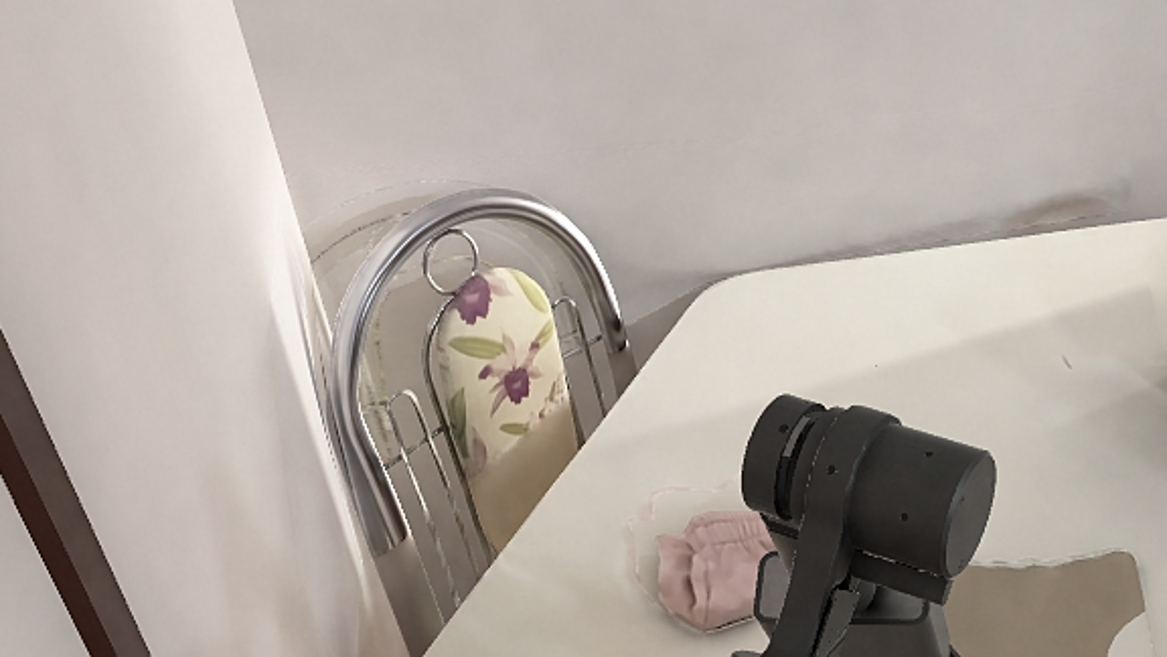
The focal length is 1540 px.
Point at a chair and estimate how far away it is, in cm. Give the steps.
Pixel: (493, 412)
Edges: (354, 509), (573, 223)
Size in pixels = √((573 - 354)² + (509 - 223)²) = 360 px
Real size ≈ 35.8 cm
Depth = focal length × real size / size in pixels = 1540 × 35.8 / 360 = 153.1 cm
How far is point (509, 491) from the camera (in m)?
1.579
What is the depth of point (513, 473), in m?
1.577
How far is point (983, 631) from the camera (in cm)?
123.4
